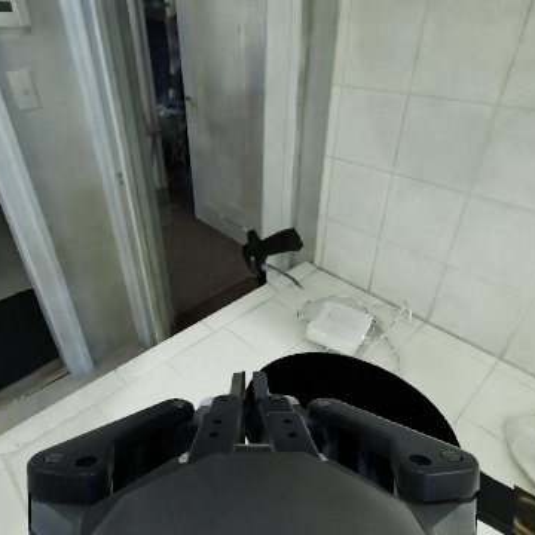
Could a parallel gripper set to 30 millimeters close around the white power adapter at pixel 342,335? No
